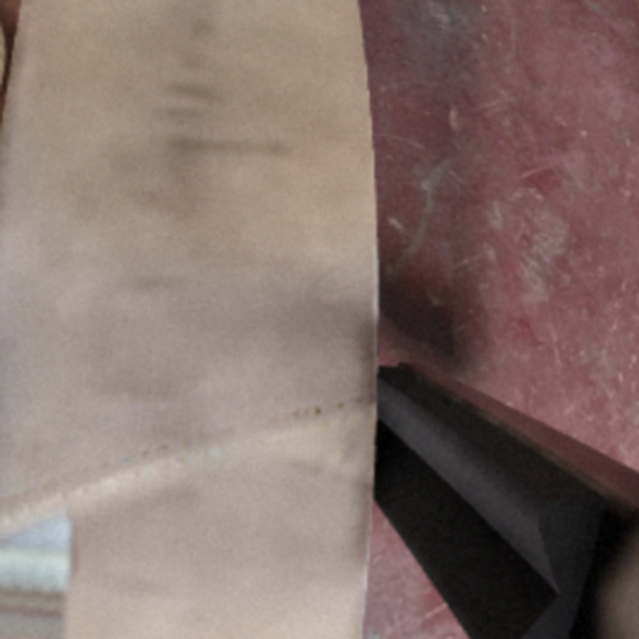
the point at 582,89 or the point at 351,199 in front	point at 351,199
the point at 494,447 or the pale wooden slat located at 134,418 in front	point at 494,447
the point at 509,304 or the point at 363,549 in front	point at 363,549
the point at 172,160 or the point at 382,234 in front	point at 172,160
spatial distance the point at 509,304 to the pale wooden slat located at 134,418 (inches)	9.3
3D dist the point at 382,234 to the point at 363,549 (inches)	8.1
